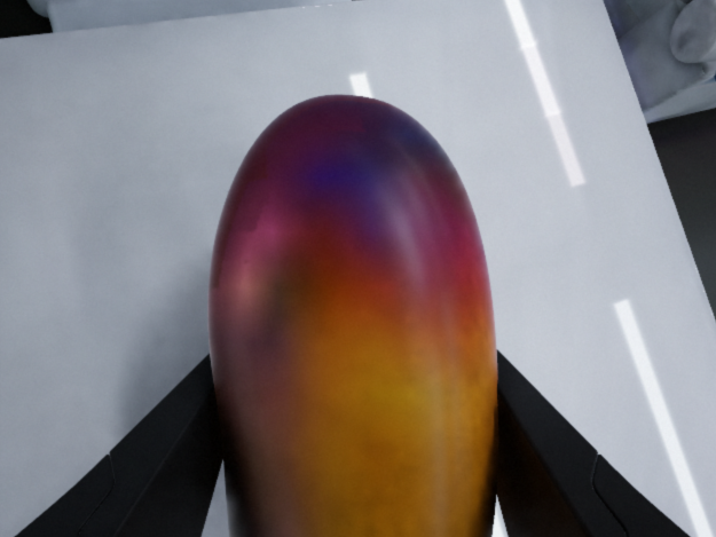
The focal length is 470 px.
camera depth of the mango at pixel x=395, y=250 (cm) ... 8.5
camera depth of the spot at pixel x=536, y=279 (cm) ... 20.9
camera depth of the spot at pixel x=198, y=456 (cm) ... 9.1
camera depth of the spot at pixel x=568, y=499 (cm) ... 7.1
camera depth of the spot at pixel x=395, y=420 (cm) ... 8.1
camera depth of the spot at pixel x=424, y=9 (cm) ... 21.8
